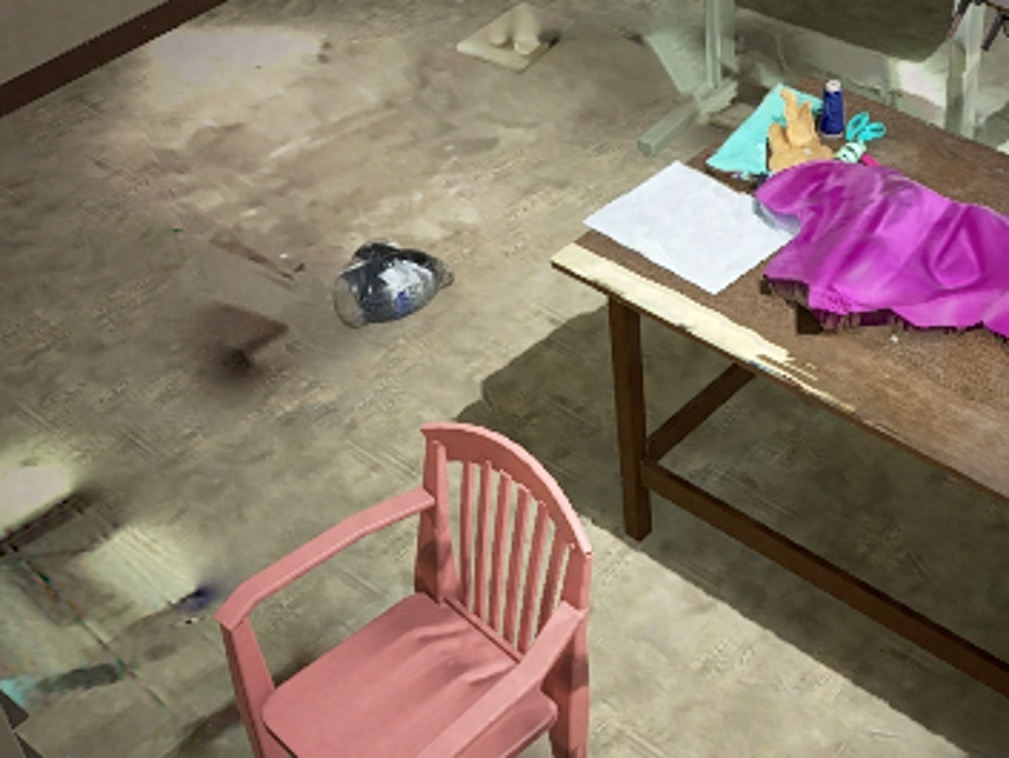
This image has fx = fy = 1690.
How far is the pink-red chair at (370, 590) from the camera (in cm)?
296.0
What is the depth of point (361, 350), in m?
4.34
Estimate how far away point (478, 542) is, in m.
3.01
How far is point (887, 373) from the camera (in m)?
3.03
